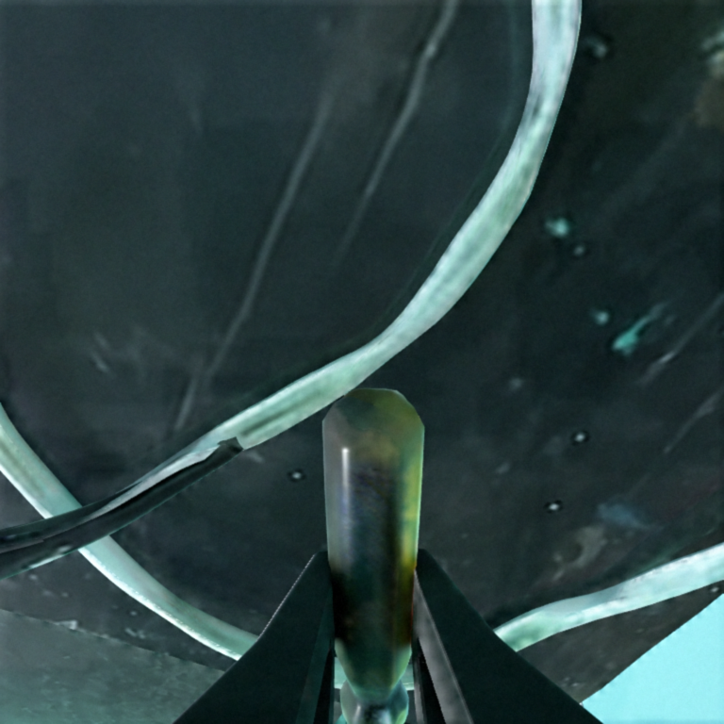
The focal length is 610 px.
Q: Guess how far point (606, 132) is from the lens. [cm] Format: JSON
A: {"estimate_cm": 11.7}
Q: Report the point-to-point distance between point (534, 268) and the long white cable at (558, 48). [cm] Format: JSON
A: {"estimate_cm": 4.4}
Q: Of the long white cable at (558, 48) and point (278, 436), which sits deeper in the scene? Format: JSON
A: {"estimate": "point (278, 436)"}
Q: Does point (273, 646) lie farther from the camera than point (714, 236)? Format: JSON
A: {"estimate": false}
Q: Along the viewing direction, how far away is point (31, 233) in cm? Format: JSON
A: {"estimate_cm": 12.7}
